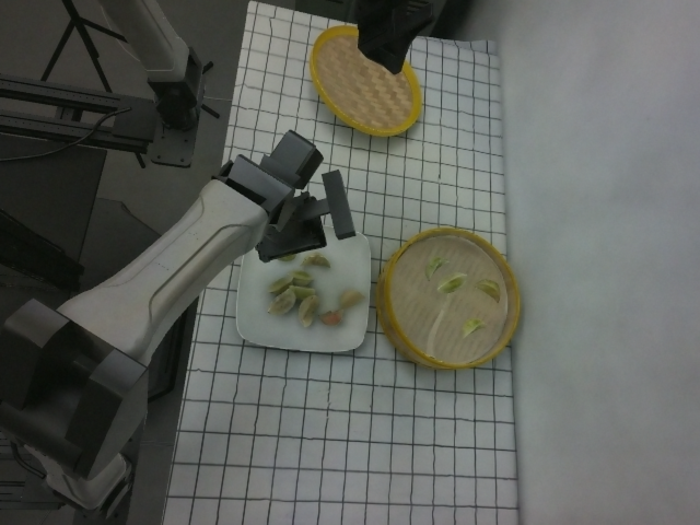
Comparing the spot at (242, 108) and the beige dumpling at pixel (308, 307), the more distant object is the spot at (242, 108).
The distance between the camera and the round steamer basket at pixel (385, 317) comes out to 746 mm.
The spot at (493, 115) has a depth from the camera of 965 mm.
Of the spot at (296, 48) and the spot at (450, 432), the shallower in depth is the spot at (450, 432).
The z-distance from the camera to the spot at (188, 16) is 1744 mm.
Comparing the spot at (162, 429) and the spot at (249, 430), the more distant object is the spot at (162, 429).
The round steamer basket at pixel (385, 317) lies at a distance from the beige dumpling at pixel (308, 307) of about 138 mm.
